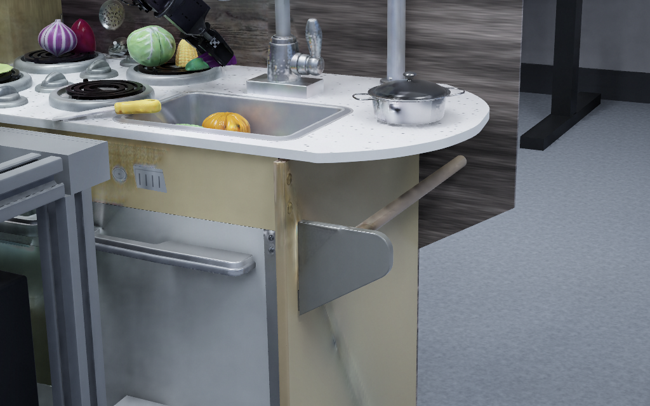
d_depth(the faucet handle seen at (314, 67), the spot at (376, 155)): 0.2 m
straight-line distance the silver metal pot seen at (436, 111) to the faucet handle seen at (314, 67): 0.2 m
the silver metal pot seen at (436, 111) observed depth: 1.4 m
